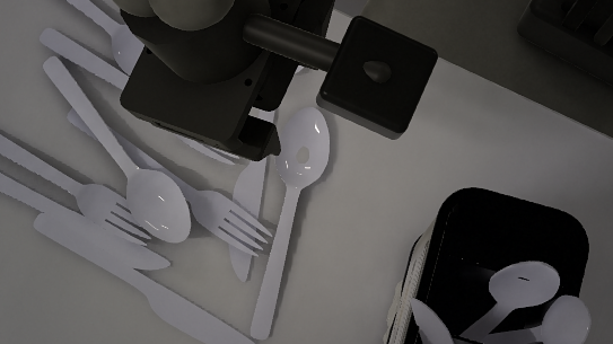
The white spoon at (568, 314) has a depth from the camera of 642 millimeters.
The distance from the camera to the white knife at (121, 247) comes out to 795 millimeters.
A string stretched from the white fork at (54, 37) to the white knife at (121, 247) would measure 144 millimeters.
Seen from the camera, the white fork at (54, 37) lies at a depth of 821 millimeters.
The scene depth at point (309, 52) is 564 millimeters.
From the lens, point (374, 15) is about 1397 millimeters away.
